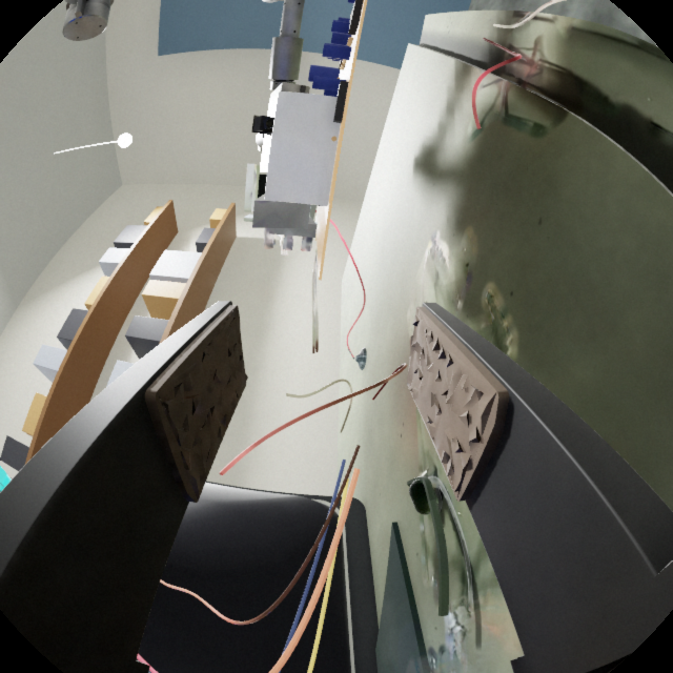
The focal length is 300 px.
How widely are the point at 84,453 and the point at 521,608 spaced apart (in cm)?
5.8

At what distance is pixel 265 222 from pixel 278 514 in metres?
0.365

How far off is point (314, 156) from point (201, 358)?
137 mm

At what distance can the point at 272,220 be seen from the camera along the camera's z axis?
7.69 inches

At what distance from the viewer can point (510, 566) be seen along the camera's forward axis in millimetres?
29

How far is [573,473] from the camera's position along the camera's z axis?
0.074 ft

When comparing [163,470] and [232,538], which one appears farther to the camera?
[232,538]

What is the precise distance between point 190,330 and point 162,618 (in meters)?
0.274

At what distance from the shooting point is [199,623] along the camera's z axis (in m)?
0.161

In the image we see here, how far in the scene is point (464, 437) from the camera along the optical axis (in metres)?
0.047

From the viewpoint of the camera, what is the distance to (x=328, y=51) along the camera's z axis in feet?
0.416

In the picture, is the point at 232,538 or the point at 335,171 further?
the point at 232,538

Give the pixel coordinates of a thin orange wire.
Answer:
(321, 580)

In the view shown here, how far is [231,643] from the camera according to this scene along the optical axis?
163 millimetres

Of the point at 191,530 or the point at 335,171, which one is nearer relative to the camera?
the point at 335,171

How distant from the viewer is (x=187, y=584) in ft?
0.604

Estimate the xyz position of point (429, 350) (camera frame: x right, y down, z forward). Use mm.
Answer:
(22, 3, 68)

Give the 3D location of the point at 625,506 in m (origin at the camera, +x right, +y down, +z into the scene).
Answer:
(0.028, 0.016, 0.015)
